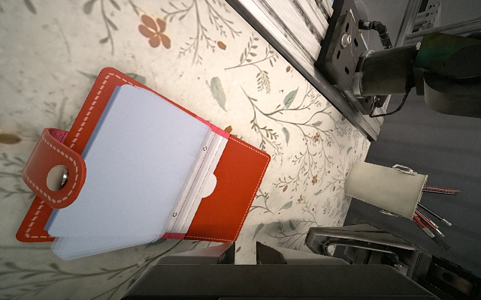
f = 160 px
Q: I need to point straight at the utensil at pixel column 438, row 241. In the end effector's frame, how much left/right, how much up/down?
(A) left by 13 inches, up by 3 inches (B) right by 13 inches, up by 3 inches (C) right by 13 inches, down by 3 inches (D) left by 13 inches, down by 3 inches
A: (C) right by 13 inches, down by 3 inches
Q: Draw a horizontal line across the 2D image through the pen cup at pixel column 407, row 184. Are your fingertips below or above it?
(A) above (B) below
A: (B) below
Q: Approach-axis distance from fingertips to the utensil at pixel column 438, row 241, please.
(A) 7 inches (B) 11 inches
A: (A) 7 inches
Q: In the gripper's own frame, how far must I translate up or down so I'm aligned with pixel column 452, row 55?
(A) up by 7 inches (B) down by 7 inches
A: (A) up by 7 inches
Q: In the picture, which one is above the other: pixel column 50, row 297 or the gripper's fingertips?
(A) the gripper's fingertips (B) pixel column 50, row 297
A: (A) the gripper's fingertips
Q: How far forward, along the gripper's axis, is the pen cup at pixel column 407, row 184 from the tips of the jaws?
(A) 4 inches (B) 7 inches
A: (B) 7 inches
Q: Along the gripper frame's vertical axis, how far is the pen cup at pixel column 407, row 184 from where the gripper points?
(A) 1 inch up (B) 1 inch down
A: (A) 1 inch up
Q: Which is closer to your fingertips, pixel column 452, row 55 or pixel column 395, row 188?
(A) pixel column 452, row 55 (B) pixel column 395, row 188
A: (A) pixel column 452, row 55
